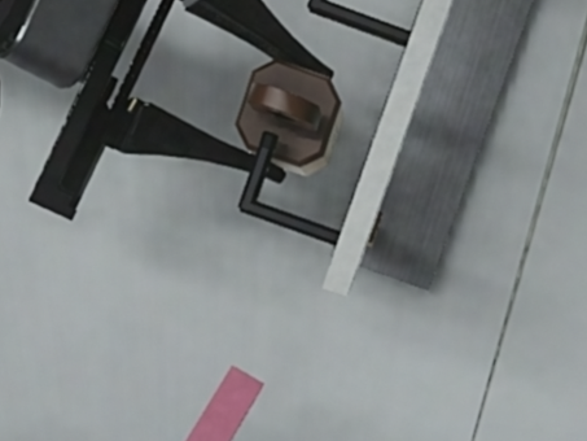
In the real scene, the board located at (443, 95) and the container located at (294, 96) are separated by seventeen centimetres, point to point.
In the real scene, the spot at pixel (302, 5) and the spot at pixel (191, 244) are separated by fifteen centimetres, point to point.
In the real scene, the spot at pixel (306, 333) and the spot at pixel (191, 279) are separated by seven centimetres, point to point.
In the real scene, the spot at pixel (351, 354) and the spot at pixel (201, 359) are separated by nine centimetres, point to point.
The depth of the container located at (294, 96) is thirty-seven centimetres.
Looking through the camera, the board located at (443, 95) is about fifty-two centimetres away.
The distance from the camera to the spot at pixel (191, 244) comes out to fifty-four centimetres.
